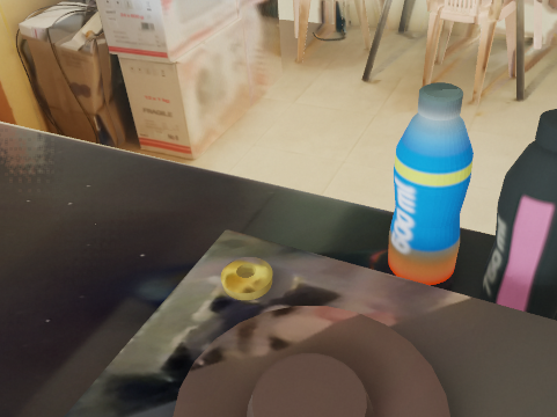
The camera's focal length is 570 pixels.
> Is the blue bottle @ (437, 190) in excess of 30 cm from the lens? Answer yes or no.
Yes
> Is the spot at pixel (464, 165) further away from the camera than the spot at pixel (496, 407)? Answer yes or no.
Yes
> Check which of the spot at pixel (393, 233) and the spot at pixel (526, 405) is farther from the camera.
The spot at pixel (393, 233)
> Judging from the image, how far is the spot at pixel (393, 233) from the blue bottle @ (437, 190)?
Roughly 7.8 cm
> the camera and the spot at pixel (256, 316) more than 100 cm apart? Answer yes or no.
No
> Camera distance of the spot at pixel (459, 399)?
Roughly 36.5 cm
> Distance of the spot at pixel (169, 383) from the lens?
Roughly 38.7 cm
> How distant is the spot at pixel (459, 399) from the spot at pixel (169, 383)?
Roughly 19.1 cm
